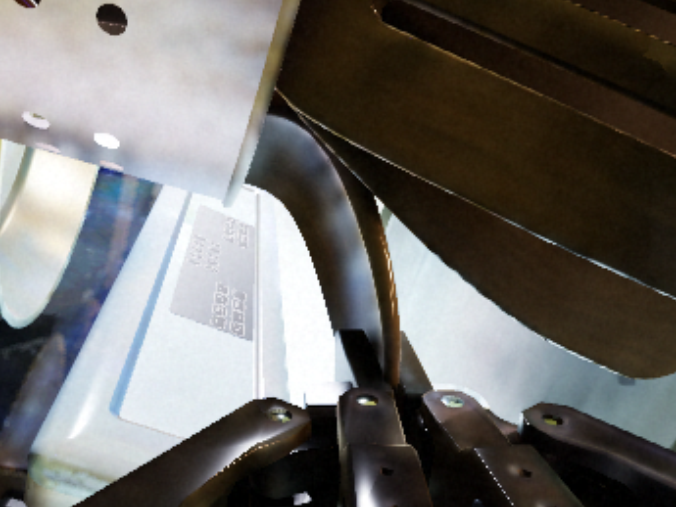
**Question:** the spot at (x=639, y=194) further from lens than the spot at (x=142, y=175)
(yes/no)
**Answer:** no

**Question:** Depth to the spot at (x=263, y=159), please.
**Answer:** Its depth is about 181 mm.

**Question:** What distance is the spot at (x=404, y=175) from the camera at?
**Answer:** That's 130 mm.

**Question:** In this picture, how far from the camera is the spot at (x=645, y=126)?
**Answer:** Its depth is about 130 mm.

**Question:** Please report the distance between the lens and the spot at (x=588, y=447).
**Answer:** Maybe 113 mm.

